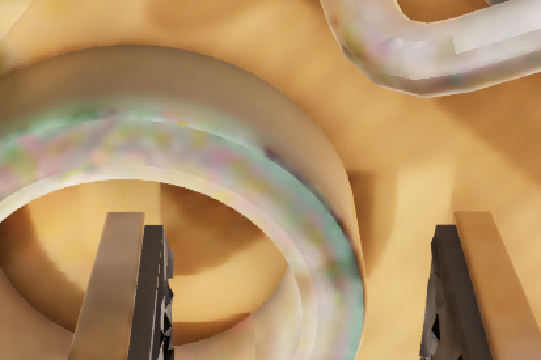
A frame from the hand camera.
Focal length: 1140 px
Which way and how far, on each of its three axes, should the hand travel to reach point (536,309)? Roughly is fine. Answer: 3 cm to the right, 1 cm down and 2 cm forward
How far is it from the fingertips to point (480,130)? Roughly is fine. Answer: 3 cm
